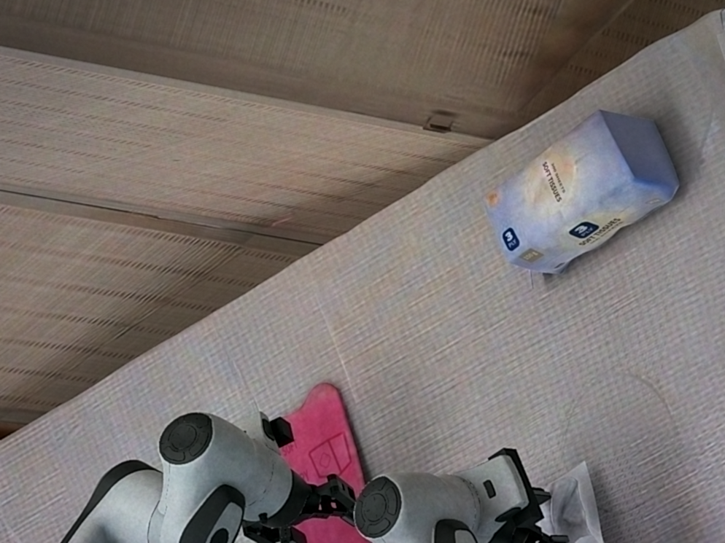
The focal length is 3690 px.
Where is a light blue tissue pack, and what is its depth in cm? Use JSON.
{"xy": [606, 190], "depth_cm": 434.9}
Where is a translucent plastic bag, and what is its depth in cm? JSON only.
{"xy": [583, 474], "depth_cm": 441.6}
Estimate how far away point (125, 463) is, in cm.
435.2
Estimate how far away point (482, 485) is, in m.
4.21
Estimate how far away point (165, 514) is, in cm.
427.4
